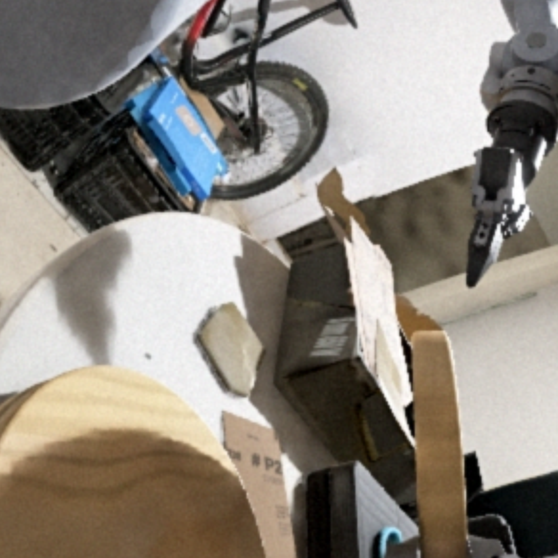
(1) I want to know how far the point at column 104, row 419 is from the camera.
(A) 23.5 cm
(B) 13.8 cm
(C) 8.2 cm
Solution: A
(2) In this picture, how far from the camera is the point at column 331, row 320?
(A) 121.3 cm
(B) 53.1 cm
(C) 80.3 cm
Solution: B
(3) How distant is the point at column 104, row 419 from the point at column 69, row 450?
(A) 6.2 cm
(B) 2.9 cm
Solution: B
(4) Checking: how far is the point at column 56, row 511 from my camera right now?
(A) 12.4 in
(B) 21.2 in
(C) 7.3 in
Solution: C
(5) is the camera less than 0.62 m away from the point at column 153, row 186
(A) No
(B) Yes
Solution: A
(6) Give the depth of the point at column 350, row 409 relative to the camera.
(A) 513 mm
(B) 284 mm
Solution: A
